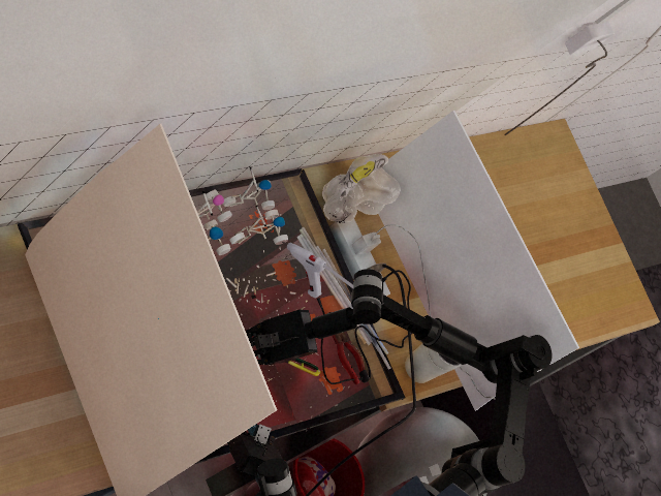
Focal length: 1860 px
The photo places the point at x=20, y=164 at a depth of 11.6 feet.
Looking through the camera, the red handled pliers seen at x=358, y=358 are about 13.9 feet away.
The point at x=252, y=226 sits 13.6 feet from the camera.
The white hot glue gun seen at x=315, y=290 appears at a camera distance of 13.9 feet.
